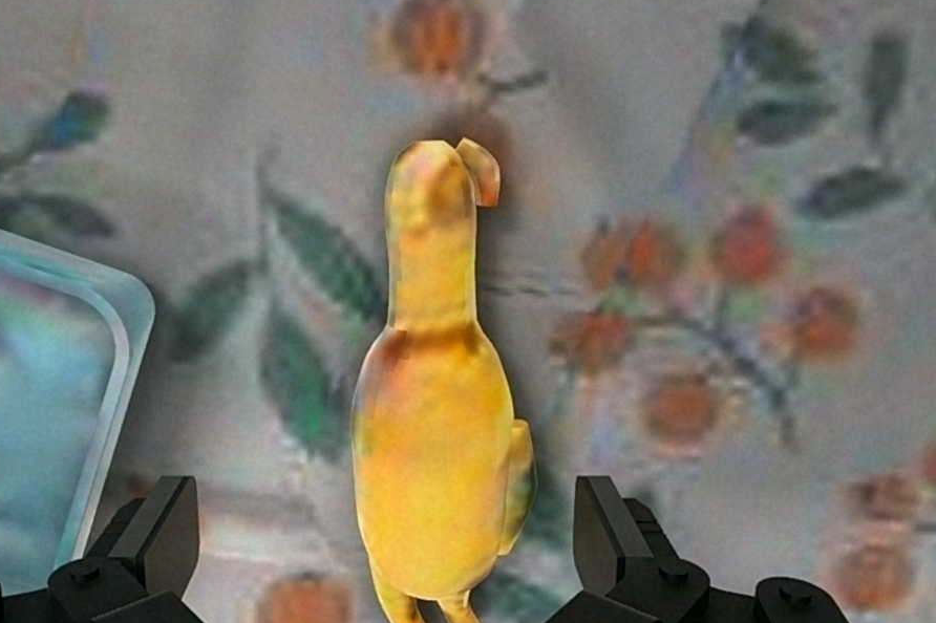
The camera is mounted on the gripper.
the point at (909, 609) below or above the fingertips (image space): below
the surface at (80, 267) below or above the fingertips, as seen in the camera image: above
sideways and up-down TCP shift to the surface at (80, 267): 76 mm left, then 51 mm up
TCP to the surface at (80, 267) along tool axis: 23 mm
